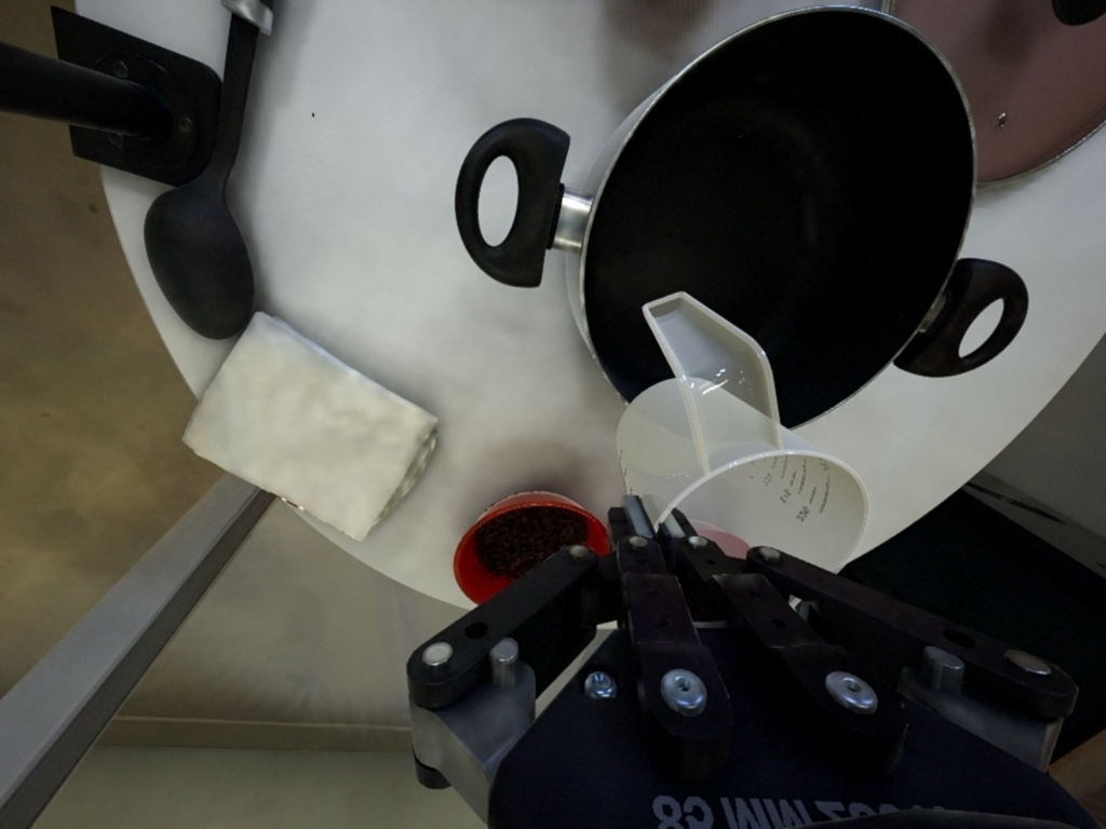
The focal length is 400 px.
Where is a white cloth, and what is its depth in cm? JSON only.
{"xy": [301, 404], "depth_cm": 33.7}
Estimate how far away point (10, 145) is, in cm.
79.8
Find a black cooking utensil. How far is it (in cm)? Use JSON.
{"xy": [214, 287], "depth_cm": 27.6}
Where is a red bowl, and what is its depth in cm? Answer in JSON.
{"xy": [464, 561], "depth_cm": 41.7}
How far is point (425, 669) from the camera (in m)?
0.076
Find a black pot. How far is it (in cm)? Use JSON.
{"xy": [825, 128], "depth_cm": 29.3}
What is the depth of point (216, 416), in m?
0.339
